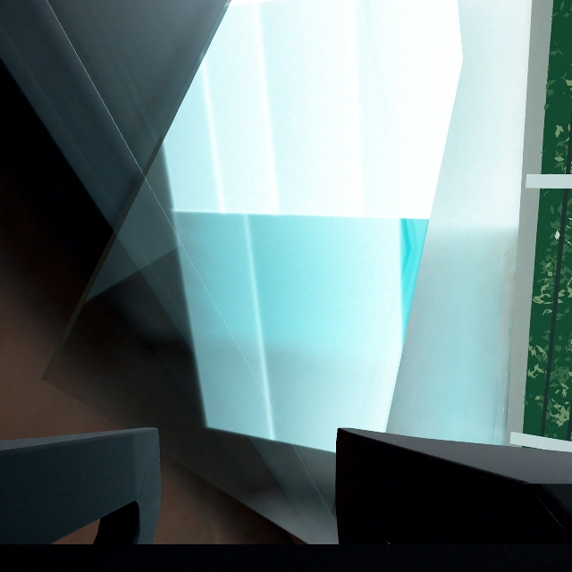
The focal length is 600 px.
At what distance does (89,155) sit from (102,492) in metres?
0.095

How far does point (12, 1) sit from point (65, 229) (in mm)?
59

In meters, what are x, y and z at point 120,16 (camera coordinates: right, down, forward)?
(-0.043, -0.070, 0.156)

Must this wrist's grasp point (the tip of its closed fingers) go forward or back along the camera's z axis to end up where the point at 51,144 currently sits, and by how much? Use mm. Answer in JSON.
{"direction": "forward", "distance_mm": 32}

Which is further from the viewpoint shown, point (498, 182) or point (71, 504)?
point (498, 182)

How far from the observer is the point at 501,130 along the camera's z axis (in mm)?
1193

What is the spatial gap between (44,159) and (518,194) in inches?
71.68

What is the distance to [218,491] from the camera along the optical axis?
0.253 m

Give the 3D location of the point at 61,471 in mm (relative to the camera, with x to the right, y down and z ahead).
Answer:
(-23, 19, 62)

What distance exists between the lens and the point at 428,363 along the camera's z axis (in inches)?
26.33

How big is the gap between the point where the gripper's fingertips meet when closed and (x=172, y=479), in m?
0.128

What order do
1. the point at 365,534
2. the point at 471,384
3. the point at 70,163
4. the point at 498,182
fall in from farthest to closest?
1. the point at 498,182
2. the point at 471,384
3. the point at 70,163
4. the point at 365,534

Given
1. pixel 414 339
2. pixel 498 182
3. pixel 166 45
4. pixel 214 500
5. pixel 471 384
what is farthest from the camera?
pixel 498 182

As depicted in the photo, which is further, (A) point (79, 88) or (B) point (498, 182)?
(B) point (498, 182)

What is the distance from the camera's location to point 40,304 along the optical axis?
0.157m

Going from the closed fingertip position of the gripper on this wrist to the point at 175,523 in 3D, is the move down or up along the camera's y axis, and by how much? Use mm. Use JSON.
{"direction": "down", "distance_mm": 58}

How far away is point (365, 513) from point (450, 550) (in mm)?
49

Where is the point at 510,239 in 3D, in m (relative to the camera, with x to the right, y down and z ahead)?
(0.609, -0.127, 1.634)

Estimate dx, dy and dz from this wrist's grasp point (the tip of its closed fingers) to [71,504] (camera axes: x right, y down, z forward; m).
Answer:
(-0.016, -0.008, -0.040)

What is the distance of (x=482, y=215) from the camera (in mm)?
1010

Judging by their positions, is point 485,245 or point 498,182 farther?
point 498,182

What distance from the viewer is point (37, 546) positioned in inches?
0.97

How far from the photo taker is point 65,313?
0.166m

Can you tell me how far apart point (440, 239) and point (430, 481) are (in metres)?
0.652

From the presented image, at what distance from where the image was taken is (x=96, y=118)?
0.147 metres

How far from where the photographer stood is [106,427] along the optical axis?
7.29 inches

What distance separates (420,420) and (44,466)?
631 millimetres
